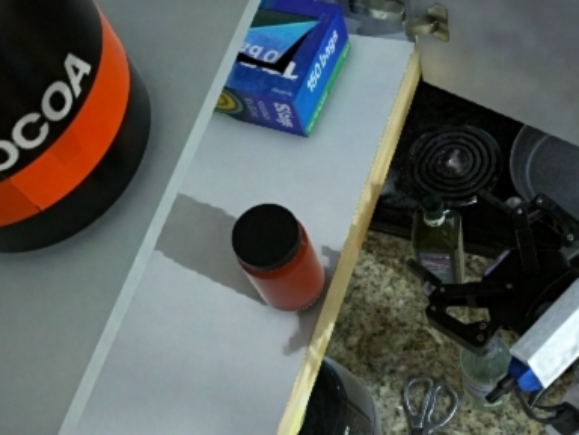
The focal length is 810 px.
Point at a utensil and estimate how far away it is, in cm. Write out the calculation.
Location: (419, 422)
Edges: (426, 376), (437, 428)
Apparent size = √((437 - 426)² + (428 - 376)²) = 53 px
Physical size ≈ 9.0 cm
Distance = focal length × physical size / apparent size = 810 × 9.0 / 53 = 137.5 cm
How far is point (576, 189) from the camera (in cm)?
142.0
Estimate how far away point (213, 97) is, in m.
0.631
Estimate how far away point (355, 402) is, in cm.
117.6
